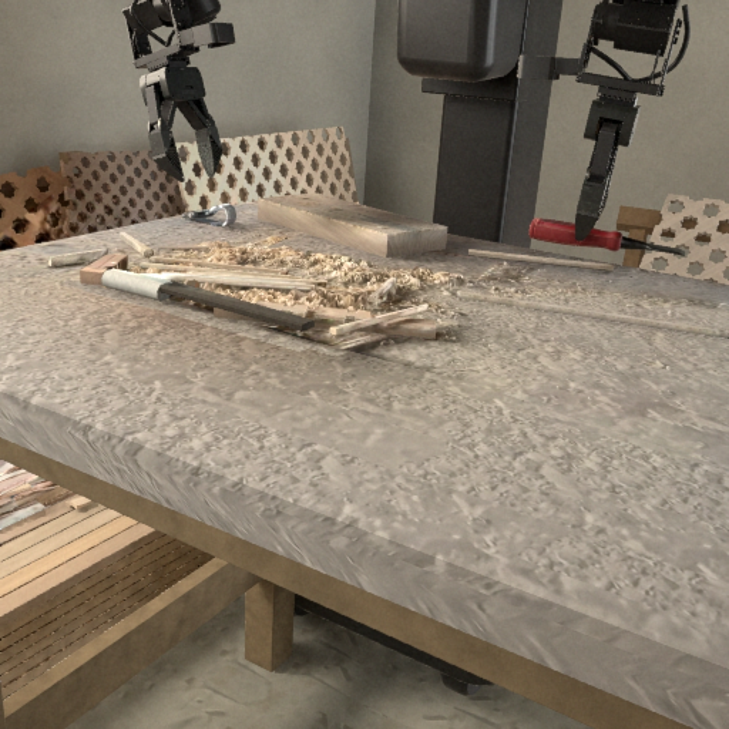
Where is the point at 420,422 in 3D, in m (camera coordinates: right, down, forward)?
(0.045, 0.046, 0.689)

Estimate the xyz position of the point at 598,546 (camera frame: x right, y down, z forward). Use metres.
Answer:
(0.145, 0.113, 0.533)

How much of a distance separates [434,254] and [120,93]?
1.560m

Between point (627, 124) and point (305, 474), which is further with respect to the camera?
point (627, 124)

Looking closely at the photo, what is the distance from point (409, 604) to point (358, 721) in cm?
116.9

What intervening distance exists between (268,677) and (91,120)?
1.562 metres

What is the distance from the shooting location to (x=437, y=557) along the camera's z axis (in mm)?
513

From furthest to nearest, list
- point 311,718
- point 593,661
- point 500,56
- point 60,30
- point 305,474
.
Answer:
point 60,30 > point 311,718 > point 500,56 > point 305,474 > point 593,661

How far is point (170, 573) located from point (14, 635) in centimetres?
36.3

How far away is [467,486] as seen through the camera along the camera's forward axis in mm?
594

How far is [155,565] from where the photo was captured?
1733 millimetres

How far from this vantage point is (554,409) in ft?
2.394

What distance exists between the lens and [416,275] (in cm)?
109.4

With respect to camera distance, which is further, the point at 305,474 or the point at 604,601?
the point at 305,474

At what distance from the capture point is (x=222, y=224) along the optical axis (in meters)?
1.305

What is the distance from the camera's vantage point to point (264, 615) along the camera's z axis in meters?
1.656

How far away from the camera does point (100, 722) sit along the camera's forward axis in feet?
5.069
